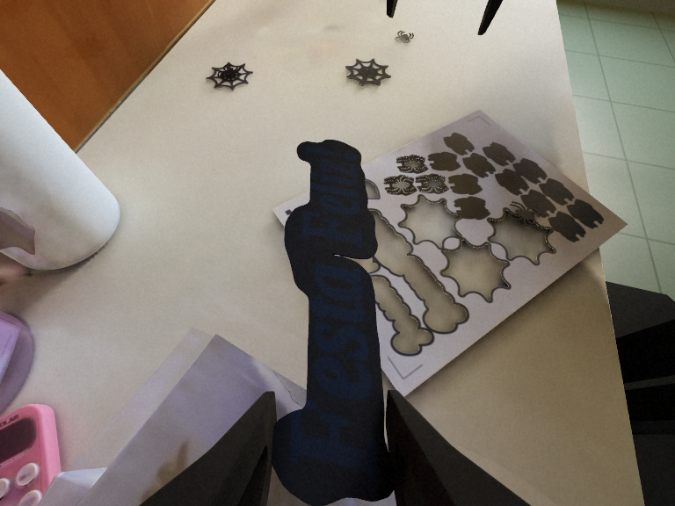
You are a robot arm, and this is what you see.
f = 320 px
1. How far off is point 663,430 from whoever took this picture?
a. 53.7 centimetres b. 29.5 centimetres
a
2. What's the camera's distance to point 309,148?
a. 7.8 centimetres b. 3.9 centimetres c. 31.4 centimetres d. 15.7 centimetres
d
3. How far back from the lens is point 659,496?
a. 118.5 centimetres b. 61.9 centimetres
b
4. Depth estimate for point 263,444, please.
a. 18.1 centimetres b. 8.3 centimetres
b
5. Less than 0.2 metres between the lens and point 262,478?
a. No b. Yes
b
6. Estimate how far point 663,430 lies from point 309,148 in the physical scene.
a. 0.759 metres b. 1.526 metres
a
